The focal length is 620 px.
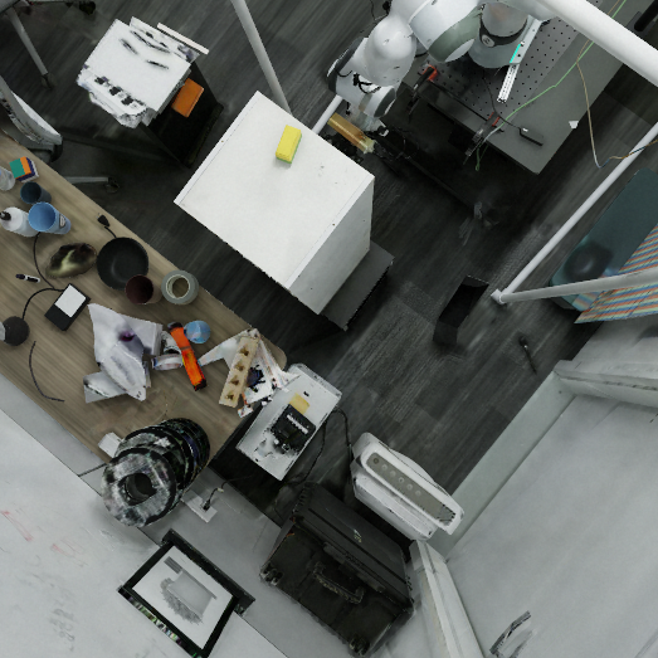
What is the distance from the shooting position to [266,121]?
1.311m

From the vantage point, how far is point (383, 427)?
2663 mm

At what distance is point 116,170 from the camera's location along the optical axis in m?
2.768

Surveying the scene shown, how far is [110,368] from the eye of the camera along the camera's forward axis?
6.264 ft

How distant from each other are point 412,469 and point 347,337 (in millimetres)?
679

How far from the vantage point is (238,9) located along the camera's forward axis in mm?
1681

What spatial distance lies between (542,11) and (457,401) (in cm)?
161.7

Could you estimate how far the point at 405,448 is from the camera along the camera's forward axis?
104.52 inches

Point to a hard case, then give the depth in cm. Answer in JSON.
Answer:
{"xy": [357, 591], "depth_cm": 203.1}

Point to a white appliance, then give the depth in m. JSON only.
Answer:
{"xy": [408, 512], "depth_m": 2.198}

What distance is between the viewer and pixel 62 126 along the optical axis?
9.152ft

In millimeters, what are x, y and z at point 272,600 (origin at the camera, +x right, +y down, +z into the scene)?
(-182, 872, 1990)

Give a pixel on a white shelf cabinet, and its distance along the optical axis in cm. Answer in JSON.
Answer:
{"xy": [305, 230], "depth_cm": 130.0}

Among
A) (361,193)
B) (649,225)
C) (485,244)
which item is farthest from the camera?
(485,244)

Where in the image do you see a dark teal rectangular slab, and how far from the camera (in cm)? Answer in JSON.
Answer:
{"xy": [594, 254], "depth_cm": 245.4}

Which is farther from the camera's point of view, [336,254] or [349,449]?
[349,449]

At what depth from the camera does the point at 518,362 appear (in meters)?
2.645

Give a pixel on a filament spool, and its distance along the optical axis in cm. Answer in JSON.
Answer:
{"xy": [146, 457], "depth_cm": 156.9}

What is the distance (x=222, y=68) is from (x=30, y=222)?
4.193 feet

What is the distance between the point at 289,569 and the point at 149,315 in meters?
0.972

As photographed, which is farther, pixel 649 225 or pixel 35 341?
pixel 649 225

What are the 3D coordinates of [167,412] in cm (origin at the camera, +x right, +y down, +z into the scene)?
(-51.9, 26.7, 198.4)
